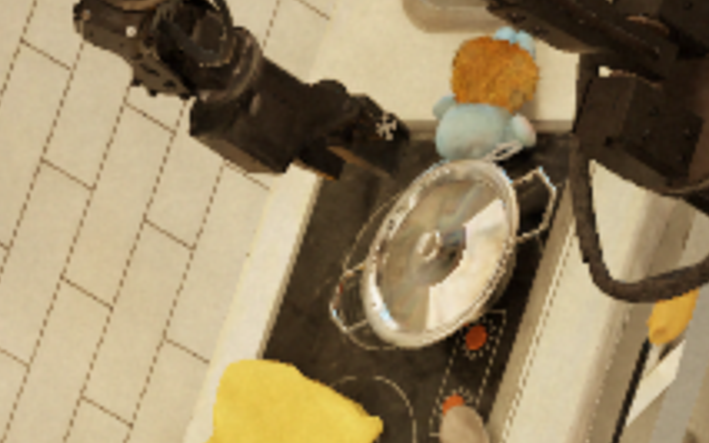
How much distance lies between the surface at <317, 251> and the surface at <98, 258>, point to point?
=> ~0.11 meters
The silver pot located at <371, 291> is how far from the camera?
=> ~2.91 meters
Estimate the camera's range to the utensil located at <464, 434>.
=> ~2.86 meters
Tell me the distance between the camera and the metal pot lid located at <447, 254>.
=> ~2.88 meters
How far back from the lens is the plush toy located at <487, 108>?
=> ~2.92 meters
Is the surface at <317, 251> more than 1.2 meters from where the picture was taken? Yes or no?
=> yes
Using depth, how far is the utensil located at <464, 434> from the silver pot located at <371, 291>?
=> ~0.10 meters
